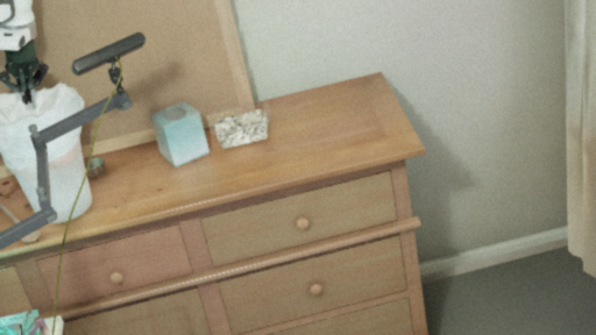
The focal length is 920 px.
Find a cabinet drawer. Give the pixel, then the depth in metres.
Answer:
(137,263), 2.571 metres

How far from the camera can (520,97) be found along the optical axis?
3.067m

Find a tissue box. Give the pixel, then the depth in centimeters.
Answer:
(189, 137), 259.5 centimeters

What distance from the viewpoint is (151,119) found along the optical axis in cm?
262.7

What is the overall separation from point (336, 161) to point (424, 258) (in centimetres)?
98.9

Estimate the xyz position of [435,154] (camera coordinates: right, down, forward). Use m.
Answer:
(0.470, -0.046, 3.119)

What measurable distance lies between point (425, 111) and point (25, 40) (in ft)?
4.461

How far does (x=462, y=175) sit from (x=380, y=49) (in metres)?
0.595

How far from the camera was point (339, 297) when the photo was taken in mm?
2770

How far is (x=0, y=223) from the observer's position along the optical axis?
2518 mm

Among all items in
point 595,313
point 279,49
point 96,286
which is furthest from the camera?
point 595,313

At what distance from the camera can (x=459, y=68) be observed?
2964 millimetres

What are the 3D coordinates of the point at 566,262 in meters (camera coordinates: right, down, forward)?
(0.960, 0.339, 3.277)

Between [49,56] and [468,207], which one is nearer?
[49,56]

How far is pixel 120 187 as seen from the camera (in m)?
2.570

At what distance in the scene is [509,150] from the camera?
3.171m

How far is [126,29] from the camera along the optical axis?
8.504 ft

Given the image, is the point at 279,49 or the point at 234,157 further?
the point at 279,49

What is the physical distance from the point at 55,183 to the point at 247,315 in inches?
28.20
